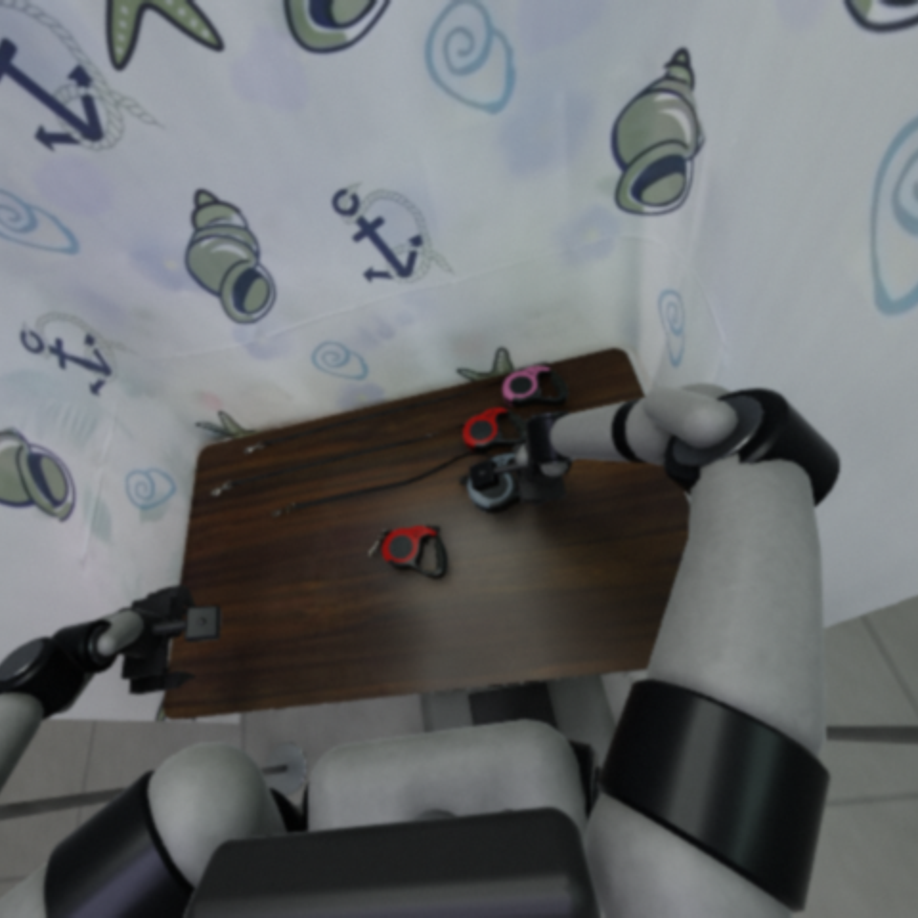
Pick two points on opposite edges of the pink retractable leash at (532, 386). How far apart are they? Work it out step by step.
Real span ≈ 12.4 cm
Edges: (502, 386), (567, 386)
Apparent span = 567 - 502 = 65 px
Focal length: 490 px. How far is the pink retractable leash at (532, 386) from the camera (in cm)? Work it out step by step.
Distance from the camera = focal length × real span / apparent span = 490 × 12.4 / 65 = 93.5 cm
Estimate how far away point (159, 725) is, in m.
1.692
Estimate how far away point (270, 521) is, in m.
1.060
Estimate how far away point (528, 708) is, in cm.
122.4
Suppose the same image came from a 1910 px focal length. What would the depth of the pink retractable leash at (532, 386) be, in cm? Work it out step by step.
Distance from the camera = focal length × real span / apparent span = 1910 × 12.4 / 65 = 364.4 cm
